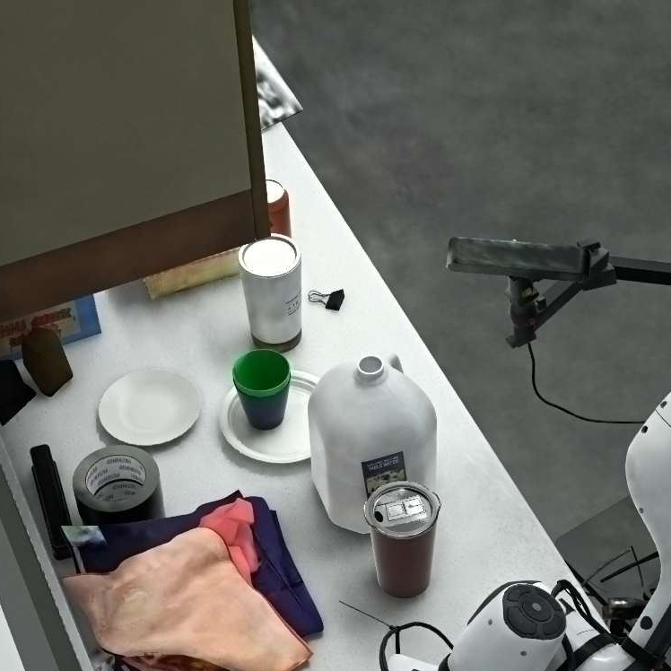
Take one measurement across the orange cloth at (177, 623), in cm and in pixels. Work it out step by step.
Actual span ~ 17.2 cm
Edge pixels: (137, 655), (241, 574)
Apparent span = sqrt((241 - 137)**2 + (655 - 574)**2) = 132 px
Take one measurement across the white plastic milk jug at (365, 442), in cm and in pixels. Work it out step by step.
Actual span ~ 16.7 cm
Edge pixels: (310, 446), (436, 437)
Apparent span = sqrt((436 - 310)**2 + (446 - 437)**2) = 126 px
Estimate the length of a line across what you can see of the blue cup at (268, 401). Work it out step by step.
Actual span ~ 6.2 cm
Edge pixels: (242, 405), (287, 399)
Apparent span = sqrt((287 - 242)**2 + (405 - 399)**2) = 45 px
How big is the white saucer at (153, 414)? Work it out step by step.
Actual span ~ 14.3 cm
Edge pixels: (98, 407), (200, 407)
Apparent span = 200 - 98 = 102 px
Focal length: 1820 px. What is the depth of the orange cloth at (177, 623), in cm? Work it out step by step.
Depth = focal length * actual span / apparent span = 1820 * 17.2 / 132 = 237.2 cm
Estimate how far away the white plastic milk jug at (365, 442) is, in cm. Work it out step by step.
Depth = focal length * actual span / apparent span = 1820 * 16.7 / 126 = 241.2 cm
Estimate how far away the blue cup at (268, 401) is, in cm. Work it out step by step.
Depth = focal length * actual span / apparent span = 1820 * 6.2 / 45 = 250.8 cm
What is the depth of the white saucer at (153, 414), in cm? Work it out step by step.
Depth = focal length * actual span / apparent span = 1820 * 14.3 / 102 = 255.2 cm
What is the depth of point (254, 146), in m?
1.955
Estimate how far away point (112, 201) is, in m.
1.923
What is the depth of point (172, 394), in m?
2.568
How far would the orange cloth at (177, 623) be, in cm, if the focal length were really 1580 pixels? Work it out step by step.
Depth = focal length * actual span / apparent span = 1580 * 17.2 / 132 = 205.9 cm
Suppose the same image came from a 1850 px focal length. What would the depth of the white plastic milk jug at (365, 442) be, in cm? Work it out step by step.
Depth = focal length * actual span / apparent span = 1850 * 16.7 / 126 = 245.2 cm
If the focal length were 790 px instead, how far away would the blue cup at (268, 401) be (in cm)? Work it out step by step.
Depth = focal length * actual span / apparent span = 790 * 6.2 / 45 = 108.8 cm
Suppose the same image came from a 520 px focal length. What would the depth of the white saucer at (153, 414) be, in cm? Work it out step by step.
Depth = focal length * actual span / apparent span = 520 * 14.3 / 102 = 72.9 cm
